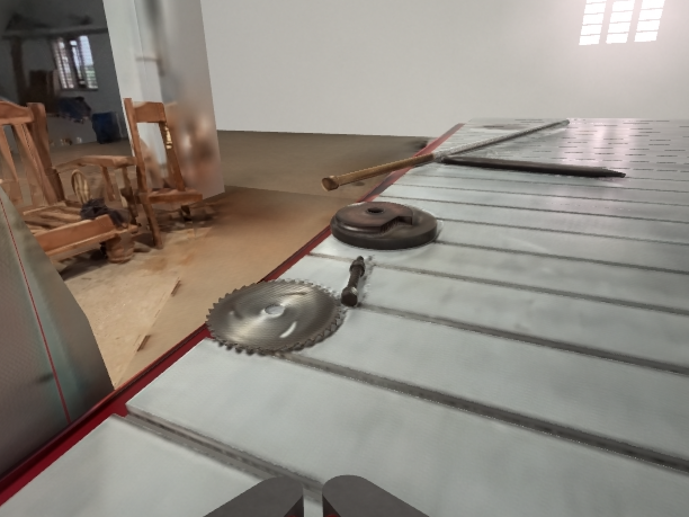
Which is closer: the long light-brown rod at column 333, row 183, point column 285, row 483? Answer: point column 285, row 483
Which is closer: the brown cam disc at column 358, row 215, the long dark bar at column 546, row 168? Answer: the brown cam disc
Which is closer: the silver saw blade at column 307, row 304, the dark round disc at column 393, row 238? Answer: the silver saw blade
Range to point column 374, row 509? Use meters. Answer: 0.146 m
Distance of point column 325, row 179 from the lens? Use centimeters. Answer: 75.3 cm
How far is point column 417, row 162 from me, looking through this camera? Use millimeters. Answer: 929 mm
